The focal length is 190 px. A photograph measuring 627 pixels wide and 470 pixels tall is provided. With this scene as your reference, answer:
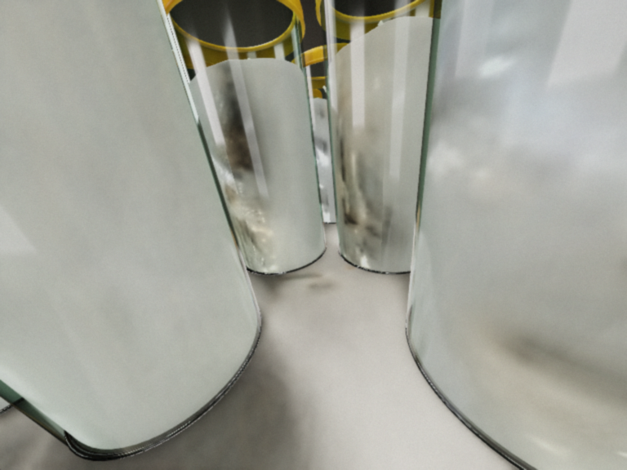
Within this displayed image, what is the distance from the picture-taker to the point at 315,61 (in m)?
0.146

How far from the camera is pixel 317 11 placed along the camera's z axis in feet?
0.310

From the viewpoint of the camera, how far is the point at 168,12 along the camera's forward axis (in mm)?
83

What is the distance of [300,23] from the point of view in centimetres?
10.1

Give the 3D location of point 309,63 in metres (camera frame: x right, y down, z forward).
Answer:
(-0.003, -0.133, 0.148)

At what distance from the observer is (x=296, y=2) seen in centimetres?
9.2

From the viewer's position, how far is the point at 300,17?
97 mm

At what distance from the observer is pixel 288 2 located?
0.286ft

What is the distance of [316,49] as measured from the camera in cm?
14.3

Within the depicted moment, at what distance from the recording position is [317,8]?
0.092 m
